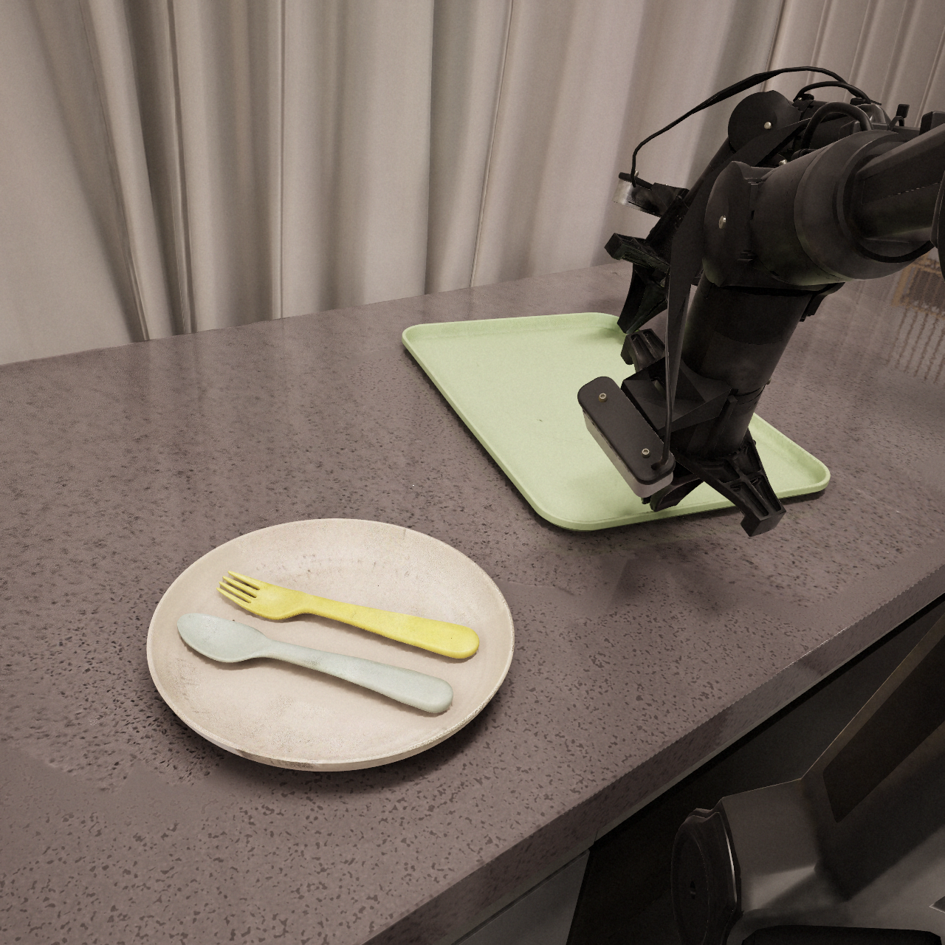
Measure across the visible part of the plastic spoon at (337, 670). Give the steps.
True size ≈ 15.8 cm
Endpoints: (177, 628), (452, 701)
Apparent size = √((452 - 177)² + (701 - 628)²) = 285 px
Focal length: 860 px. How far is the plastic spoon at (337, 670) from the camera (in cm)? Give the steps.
Distance = focal length × true size / apparent size = 860 × 15.8 / 285 = 47.7 cm
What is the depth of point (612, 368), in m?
0.88
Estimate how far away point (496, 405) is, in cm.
77.8
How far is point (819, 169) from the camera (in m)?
0.33
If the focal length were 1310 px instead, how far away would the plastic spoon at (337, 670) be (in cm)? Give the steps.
Distance = focal length × true size / apparent size = 1310 × 15.8 / 285 = 72.6 cm
